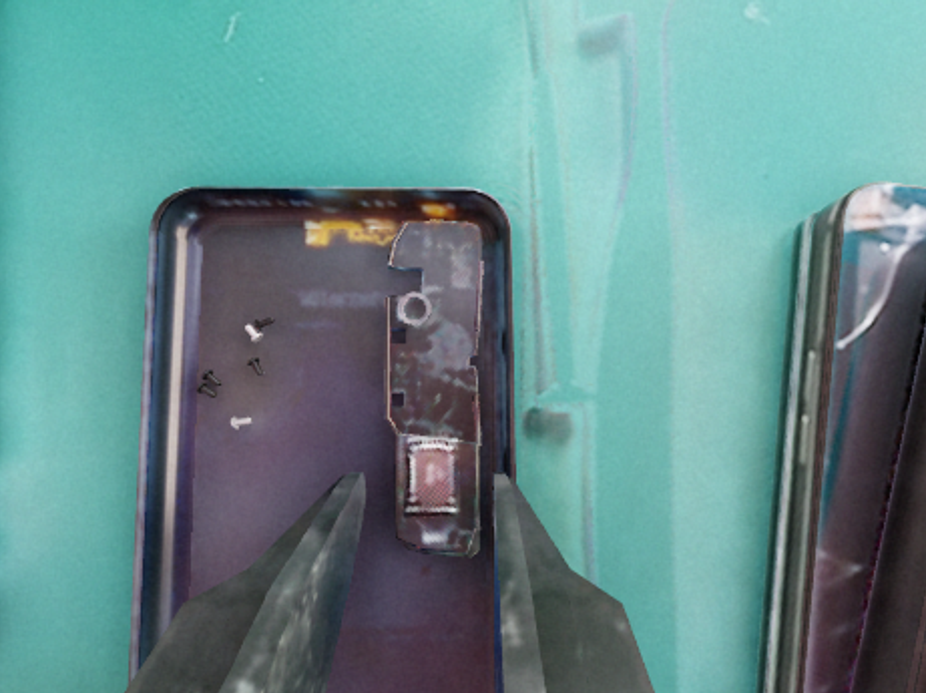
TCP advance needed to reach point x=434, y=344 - 1.8 centimetres
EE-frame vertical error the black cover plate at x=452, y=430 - up 0.7 centimetres
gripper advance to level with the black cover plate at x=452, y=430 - 0.9 centimetres
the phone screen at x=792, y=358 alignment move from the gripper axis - right 7.9 centimetres; up 2.1 centimetres
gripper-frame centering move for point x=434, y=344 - right 0.1 centimetres; up 2.3 centimetres
